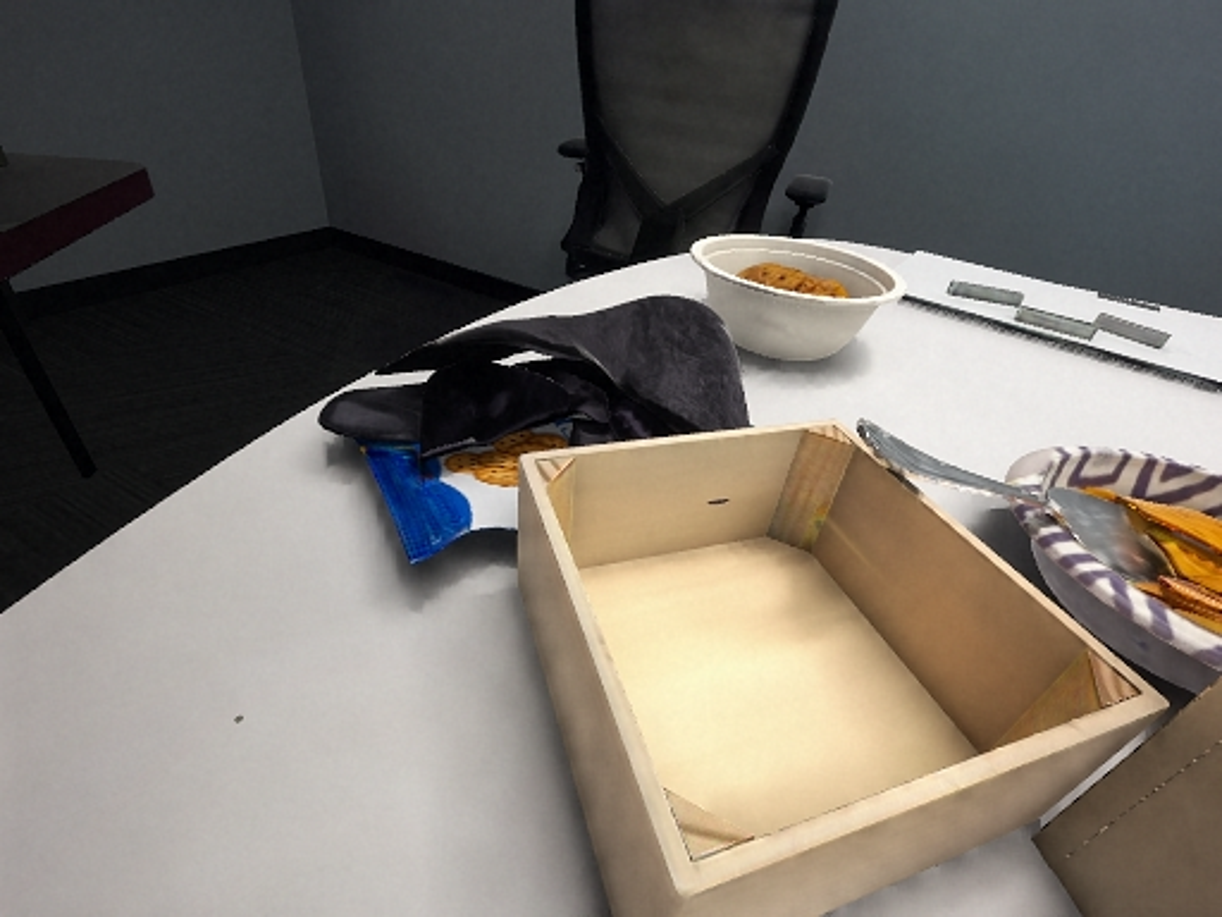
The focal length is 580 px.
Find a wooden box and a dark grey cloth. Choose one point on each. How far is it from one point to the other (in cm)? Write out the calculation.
Wooden box: pixel (803, 634), depth ~ 21.7 cm
Dark grey cloth: pixel (657, 357), depth ~ 28.2 cm
Offset in the image plane ~ 12.5 cm
Depth offset = 28.2 - 21.7 = 6.5 cm
Total distance = sqrt(offset in the image plane**2 + depth offset**2) = sqrt(12.5**2 + 6.5**2) = 14.1 cm
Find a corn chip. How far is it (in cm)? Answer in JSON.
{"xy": [1196, 524], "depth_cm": 25.1}
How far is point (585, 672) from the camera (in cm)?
14.0
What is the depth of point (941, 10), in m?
1.420
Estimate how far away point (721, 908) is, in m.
0.109
